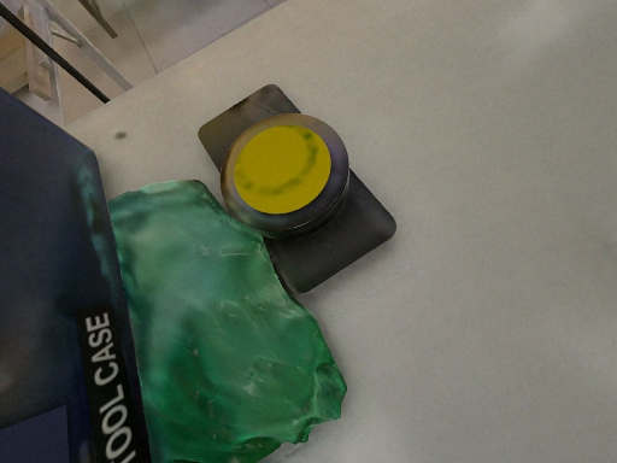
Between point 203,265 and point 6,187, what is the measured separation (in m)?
0.10

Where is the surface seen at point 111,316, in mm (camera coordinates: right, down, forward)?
(-103, 44, 117)

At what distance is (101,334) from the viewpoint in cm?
10.7

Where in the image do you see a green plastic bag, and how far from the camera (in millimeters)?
(207,334), 96 millimeters

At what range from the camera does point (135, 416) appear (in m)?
0.10

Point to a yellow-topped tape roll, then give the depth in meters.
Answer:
(294, 195), 0.105 meters

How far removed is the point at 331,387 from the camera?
0.10 m

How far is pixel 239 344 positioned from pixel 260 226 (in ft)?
0.17

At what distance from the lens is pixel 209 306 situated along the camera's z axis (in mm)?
98

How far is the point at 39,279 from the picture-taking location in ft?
0.32

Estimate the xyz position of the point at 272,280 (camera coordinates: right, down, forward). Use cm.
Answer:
(-1.7, 2.4, 10.9)

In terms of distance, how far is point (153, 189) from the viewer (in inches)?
4.94

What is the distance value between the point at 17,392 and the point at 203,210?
0.291ft

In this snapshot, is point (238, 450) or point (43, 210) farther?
point (43, 210)

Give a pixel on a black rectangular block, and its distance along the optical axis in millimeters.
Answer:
[344, 246], 112 millimeters

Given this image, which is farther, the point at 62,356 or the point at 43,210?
the point at 43,210

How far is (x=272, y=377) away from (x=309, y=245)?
2.36 inches

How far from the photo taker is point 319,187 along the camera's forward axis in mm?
104

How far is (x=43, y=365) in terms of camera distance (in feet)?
0.28
